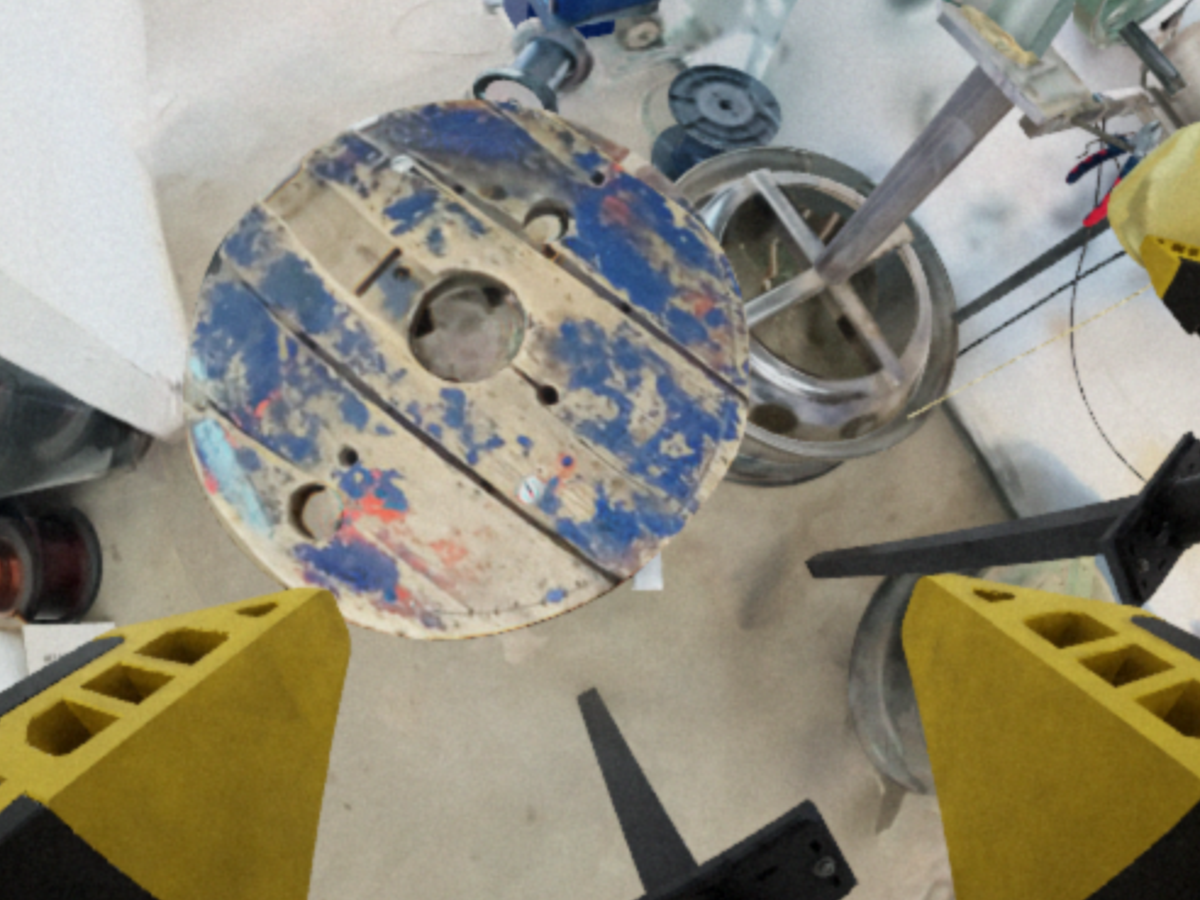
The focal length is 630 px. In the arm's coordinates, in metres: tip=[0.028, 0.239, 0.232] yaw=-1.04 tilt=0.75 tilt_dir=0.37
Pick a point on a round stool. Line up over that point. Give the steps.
Round stool: pixel (364, 332)
Spot straight below the gripper: (558, 590)
Offset right in the picture ≈ -0.140 m
Offset up in the picture ≈ 0.178 m
Picture right, in the arm's axes = (cos(yaw), sin(yaw)) = (cos(-1.04), sin(-1.04)) = (0.506, -0.862)
Picture up, in the arm's axes = (-sin(yaw), cos(yaw)) = (0.862, 0.506)
Move = offset right · picture right + offset up · picture up = -0.140 · (0.506, -0.862) + 0.178 · (0.862, 0.506) = (0.083, 0.211) m
New position = tip + move = (0.028, 0.239) + (0.083, 0.211) = (0.111, 0.450) m
Distance to move = √(0.083² + 0.211²) = 0.227 m
Lined up before moving (within 0.02 m)? 0.227 ≥ 0.02, so no
